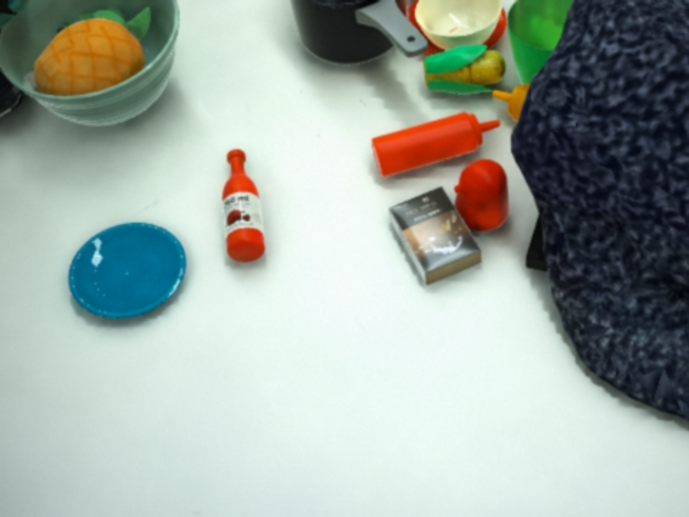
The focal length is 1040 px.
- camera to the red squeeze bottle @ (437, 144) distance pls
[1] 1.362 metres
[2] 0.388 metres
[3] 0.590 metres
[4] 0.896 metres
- 4
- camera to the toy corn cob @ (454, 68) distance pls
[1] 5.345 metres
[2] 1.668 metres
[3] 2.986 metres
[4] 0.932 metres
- 4
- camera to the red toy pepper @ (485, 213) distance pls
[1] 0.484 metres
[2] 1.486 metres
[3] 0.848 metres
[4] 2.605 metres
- 3
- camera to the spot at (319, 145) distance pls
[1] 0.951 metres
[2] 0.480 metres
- 1
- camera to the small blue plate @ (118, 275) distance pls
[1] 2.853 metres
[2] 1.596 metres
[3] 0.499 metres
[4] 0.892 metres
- 4
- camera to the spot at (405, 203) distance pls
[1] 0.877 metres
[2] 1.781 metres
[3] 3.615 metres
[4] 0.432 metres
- 1
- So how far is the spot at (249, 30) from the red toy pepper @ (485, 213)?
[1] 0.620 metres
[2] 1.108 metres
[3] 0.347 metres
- 3
